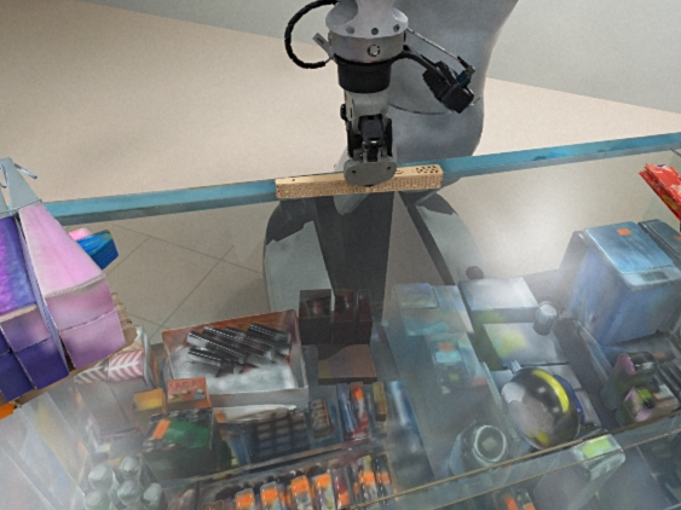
Seen from the camera, the spot at pixel (48, 375) lies at a depth of 35.3 cm.
From where the picture was taken, the beige wooden fan at (404, 180) is about 56.8 cm away.
The spot at pixel (59, 271) appears at a camera distance of 33.0 cm.
Out of the spot at pixel (491, 22) and the spot at pixel (35, 331), the one further from the camera is the spot at pixel (491, 22).
The spot at pixel (427, 30) has a depth from the camera of 63.9 cm.
The distance from the camera to the spot at pixel (294, 179) comes out to 55.6 cm.
